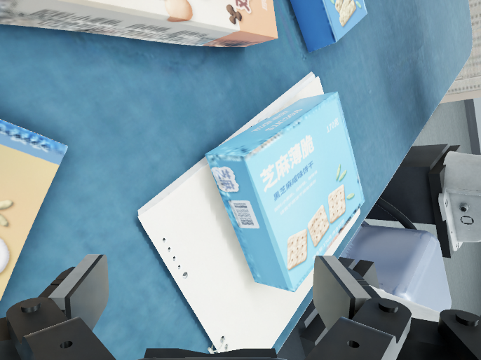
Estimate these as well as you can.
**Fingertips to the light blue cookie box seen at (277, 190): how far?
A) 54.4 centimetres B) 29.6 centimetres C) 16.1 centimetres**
C

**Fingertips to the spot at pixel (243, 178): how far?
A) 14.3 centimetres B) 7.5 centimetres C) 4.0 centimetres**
A

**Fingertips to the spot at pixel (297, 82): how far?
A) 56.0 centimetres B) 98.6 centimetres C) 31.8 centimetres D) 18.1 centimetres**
C

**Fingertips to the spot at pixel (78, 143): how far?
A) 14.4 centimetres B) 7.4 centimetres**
A

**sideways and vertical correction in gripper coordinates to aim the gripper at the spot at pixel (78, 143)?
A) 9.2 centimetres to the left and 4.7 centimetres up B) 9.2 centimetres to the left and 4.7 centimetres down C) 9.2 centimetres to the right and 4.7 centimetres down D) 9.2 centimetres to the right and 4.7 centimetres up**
A

